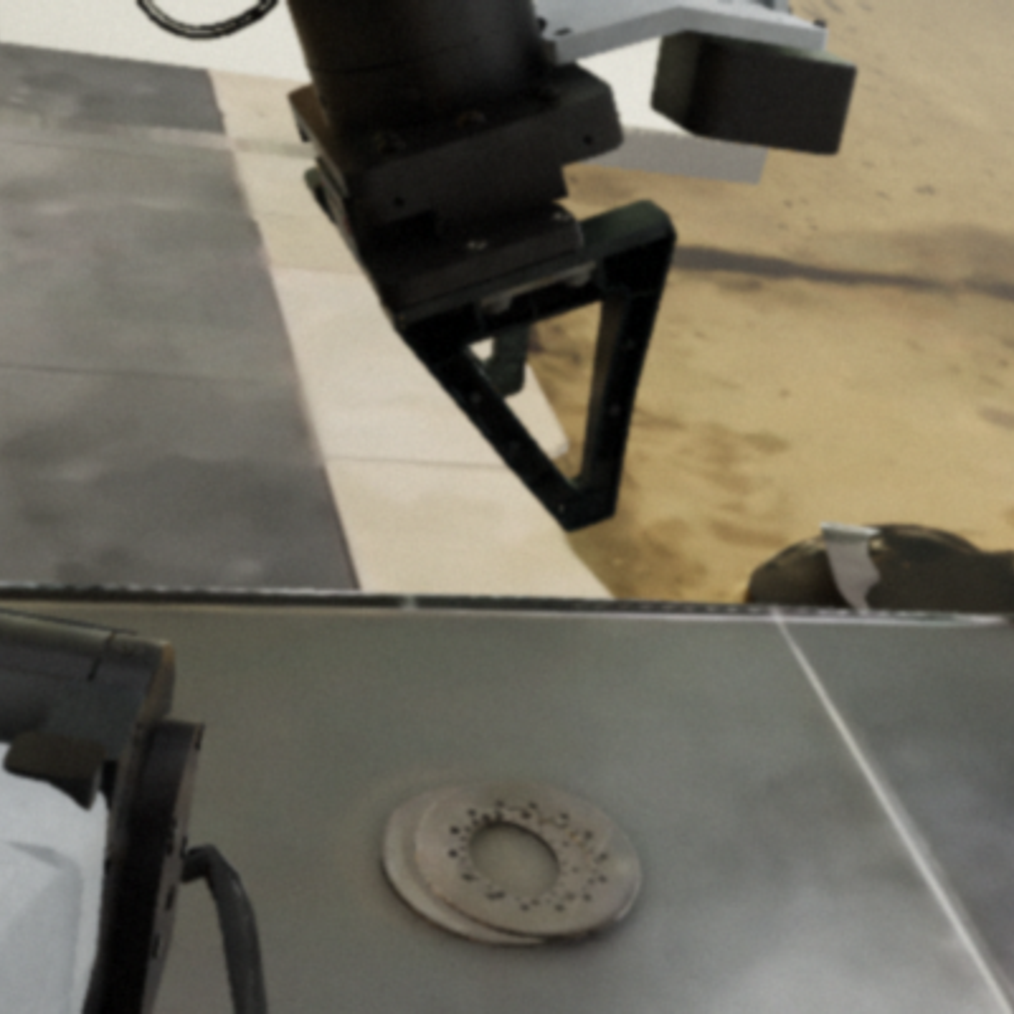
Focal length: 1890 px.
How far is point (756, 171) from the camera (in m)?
2.079
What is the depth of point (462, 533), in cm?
120.2
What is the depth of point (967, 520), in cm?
150.2
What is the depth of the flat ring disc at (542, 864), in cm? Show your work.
True span ≈ 9.5 cm
Opposite edges: (416, 833), (638, 888)
Span in the image = √((638 - 416)² + (888 - 833)²) = 229 px
Distance = focal length × true span / span in the image = 1890 × 9.5 / 229 = 78.4 cm
